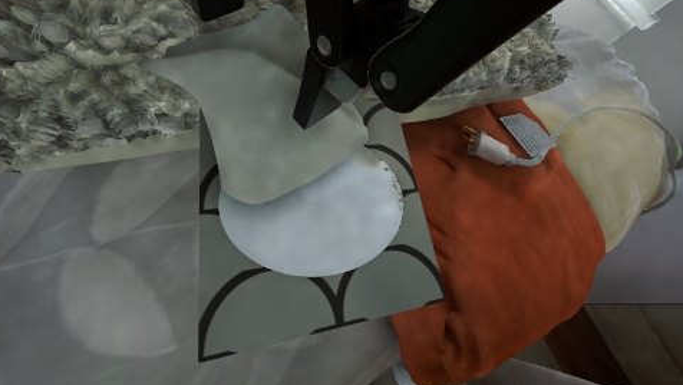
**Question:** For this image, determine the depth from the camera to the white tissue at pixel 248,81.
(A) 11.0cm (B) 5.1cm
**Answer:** A

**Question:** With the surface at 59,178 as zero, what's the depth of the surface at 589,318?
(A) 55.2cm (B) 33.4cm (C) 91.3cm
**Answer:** C

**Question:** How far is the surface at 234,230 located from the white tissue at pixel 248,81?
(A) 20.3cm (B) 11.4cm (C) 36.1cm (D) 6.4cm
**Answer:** D

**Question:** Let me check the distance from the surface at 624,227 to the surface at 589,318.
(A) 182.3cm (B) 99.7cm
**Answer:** B

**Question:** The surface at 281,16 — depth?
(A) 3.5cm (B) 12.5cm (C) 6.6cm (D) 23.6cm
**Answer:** B

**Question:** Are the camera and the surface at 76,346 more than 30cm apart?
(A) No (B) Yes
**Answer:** A

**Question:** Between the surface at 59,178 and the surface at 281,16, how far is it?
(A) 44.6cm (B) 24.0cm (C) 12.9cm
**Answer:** B

